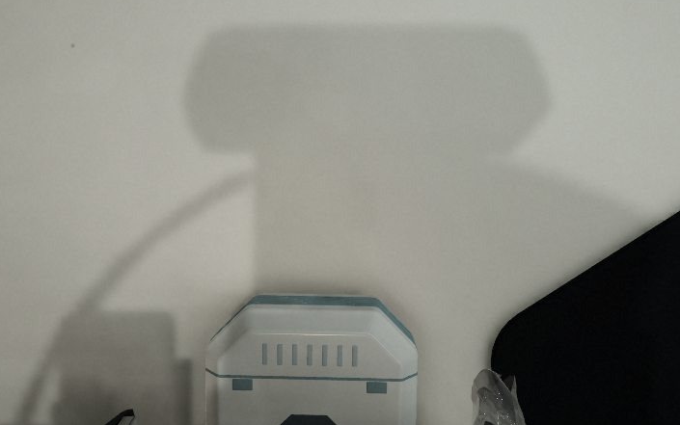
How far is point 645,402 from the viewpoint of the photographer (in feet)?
0.384

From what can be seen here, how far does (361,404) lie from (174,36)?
3.63 inches

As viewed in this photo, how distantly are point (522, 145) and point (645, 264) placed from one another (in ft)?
0.131

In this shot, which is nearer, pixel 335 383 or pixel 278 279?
pixel 335 383

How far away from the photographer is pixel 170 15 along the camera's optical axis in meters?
0.117

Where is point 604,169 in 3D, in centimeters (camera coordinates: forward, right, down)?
(11.7, 6.2, -1.0)

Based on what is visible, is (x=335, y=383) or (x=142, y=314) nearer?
(x=335, y=383)

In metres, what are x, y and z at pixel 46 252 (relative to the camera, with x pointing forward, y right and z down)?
(0.122, -0.071, 0.010)

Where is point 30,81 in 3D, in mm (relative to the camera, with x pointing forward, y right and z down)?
(119, -73, -31)

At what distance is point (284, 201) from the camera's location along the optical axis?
0.392ft

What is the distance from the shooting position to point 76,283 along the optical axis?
0.402ft

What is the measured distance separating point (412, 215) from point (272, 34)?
5.3 cm

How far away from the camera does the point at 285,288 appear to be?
4.76 inches

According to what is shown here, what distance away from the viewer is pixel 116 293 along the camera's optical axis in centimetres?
12.2

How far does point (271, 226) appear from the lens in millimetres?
120

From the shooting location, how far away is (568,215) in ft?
0.386

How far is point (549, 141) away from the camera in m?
0.116

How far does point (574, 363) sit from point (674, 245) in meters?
0.036

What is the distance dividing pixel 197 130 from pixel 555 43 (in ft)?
0.281

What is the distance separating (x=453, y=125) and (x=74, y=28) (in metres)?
0.091
